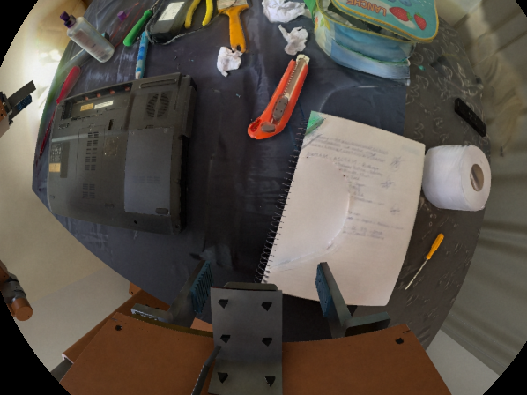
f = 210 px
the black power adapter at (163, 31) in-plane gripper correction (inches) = 8.0 to the left, 13.1 up
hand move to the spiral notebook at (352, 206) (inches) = 4.7 to the right, 0.8 up, 4.9 forward
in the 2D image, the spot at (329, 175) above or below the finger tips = above
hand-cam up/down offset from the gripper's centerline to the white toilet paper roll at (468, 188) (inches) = 2.1 up
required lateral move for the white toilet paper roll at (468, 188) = right
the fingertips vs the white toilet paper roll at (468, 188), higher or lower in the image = lower
